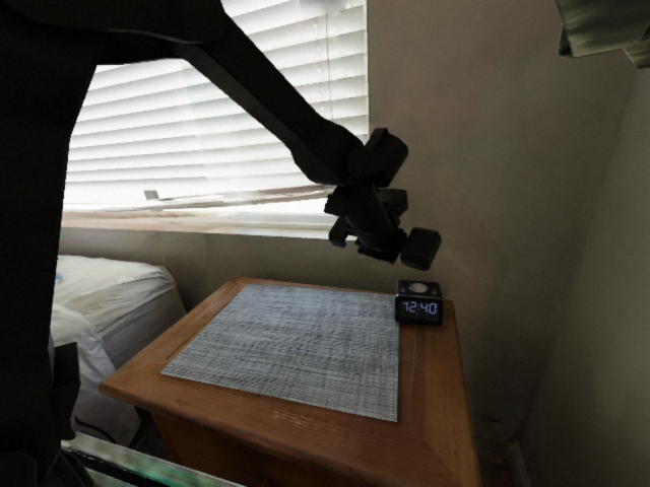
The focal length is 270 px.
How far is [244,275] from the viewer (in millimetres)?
969

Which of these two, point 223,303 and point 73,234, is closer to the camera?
point 223,303

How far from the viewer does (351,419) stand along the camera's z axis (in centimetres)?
40.5

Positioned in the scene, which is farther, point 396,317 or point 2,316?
point 396,317

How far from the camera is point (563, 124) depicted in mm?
518

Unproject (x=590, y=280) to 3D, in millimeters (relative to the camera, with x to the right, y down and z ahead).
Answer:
(550, 77, 553)

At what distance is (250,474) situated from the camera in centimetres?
51.2

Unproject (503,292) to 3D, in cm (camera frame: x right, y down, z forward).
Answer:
(45.6, 12.6, 68.2)

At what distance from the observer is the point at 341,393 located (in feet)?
1.46

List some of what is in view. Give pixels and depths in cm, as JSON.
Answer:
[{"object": "black alarm clock", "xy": [412, 309], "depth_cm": 57.6}, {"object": "grey placemat", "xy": [312, 357], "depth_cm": 52.2}]

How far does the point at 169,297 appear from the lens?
2.925 ft

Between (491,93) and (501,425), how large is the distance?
3.148 feet

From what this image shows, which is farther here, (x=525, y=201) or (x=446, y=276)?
(x=446, y=276)

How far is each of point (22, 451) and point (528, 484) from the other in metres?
1.10

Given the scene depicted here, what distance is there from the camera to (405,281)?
2.068 feet

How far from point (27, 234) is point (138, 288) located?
779 millimetres

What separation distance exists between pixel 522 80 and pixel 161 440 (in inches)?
61.50

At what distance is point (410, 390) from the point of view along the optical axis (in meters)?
0.44
